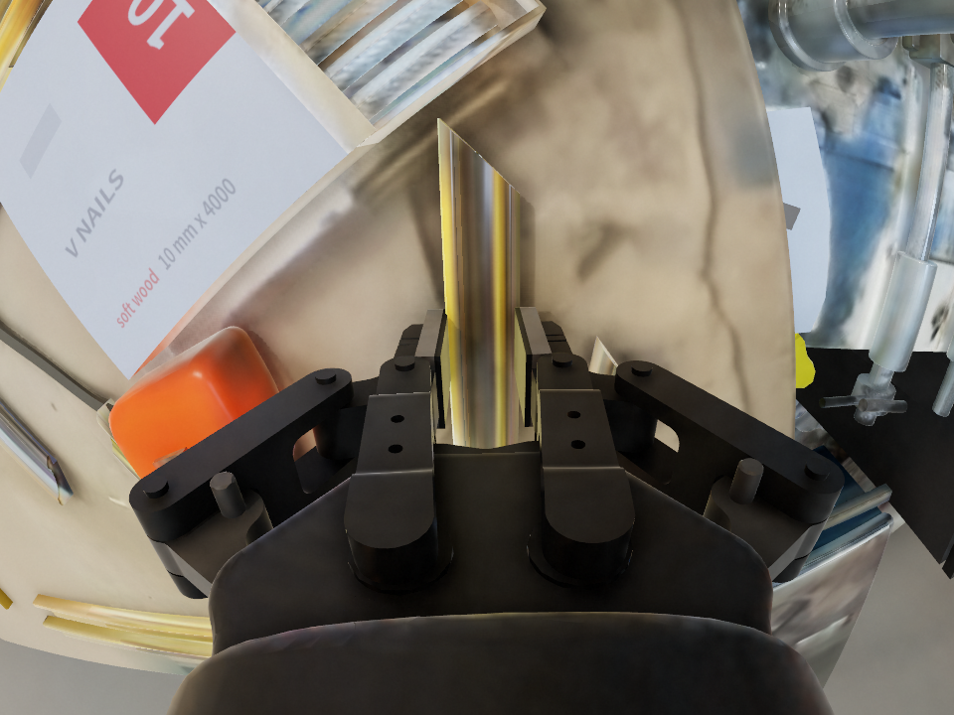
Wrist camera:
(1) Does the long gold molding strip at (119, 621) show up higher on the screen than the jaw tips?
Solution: no
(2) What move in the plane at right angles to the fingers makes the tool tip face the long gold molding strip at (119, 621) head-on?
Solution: left 27.7 cm; down 24.4 cm
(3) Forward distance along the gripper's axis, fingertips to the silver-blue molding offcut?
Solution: 1.6 cm
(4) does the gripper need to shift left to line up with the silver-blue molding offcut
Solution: yes
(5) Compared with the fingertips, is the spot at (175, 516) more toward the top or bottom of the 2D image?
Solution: bottom
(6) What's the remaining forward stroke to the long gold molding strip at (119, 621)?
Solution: 1.3 cm
